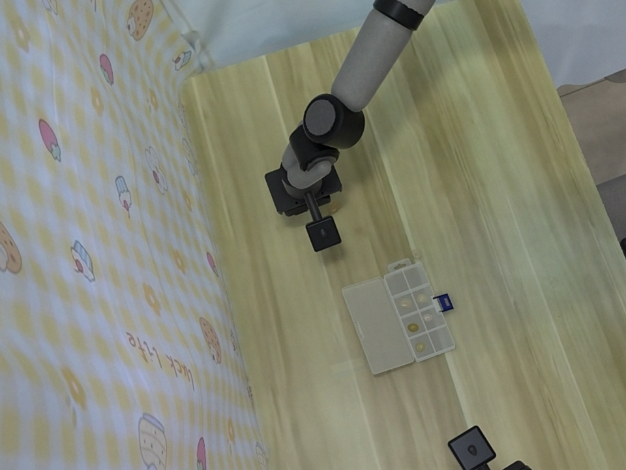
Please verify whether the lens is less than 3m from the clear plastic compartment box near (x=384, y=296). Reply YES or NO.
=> YES
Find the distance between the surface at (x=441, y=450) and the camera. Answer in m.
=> 1.20
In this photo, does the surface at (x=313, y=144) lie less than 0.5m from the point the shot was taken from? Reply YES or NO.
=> NO
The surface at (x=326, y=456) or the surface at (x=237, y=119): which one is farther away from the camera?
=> surface at (x=237, y=119)
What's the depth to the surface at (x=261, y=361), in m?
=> 1.27
